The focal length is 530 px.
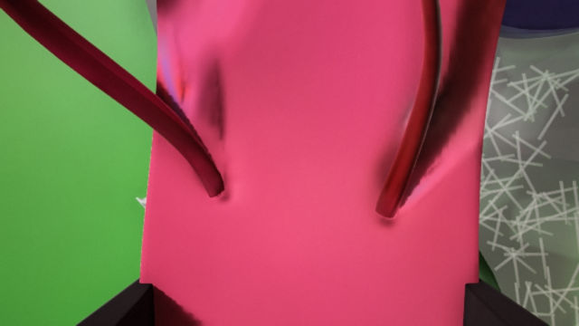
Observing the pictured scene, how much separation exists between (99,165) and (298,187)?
0.371 feet

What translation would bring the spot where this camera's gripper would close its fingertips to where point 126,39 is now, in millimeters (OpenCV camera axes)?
(-60, -70, 67)

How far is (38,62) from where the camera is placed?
0.183 meters

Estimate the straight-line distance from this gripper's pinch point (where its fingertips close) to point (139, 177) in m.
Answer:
0.095

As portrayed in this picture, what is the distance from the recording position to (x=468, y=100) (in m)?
0.093

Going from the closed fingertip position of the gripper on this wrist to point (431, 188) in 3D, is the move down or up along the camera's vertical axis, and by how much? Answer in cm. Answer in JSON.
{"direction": "up", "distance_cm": 2.3}

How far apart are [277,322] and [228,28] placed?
0.181 ft

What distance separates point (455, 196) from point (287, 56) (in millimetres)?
39

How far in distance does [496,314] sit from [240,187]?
0.048m

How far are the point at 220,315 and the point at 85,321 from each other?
2.6cm

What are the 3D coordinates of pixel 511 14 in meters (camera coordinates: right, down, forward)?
(0.066, -0.044, 0.157)

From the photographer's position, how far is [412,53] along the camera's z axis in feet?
0.300

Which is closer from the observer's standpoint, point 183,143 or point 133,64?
point 183,143

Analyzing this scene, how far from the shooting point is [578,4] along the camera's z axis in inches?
6.20

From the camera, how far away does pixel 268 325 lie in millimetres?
101

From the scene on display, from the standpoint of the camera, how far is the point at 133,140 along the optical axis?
185 millimetres

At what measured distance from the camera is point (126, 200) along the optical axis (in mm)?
188

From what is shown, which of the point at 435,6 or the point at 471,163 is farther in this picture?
the point at 471,163

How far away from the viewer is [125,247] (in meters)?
0.190

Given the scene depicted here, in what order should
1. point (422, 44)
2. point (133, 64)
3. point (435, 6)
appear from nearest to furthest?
point (435, 6)
point (422, 44)
point (133, 64)

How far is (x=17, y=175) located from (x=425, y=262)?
0.151 metres

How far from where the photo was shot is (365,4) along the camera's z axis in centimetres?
9.0

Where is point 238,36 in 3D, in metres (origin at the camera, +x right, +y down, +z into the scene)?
(-0.009, -0.022, 0.092)

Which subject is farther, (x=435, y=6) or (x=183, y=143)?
(x=183, y=143)

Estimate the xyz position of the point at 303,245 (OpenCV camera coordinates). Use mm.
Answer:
(3, 15, 99)

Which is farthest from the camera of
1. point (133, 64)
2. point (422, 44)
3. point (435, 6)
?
point (133, 64)

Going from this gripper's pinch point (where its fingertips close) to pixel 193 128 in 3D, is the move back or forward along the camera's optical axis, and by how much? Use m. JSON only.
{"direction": "back", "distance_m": 0.019}
